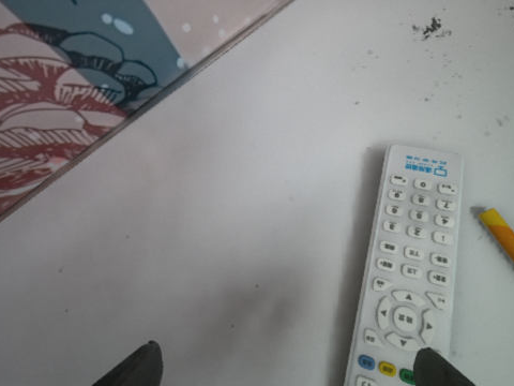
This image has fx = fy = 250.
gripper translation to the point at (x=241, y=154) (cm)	left: 4, up: 4 and forward: 15
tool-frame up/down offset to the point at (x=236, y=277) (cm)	down: 3
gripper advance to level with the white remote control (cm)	6
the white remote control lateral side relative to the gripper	right
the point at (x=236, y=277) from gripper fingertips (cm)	10
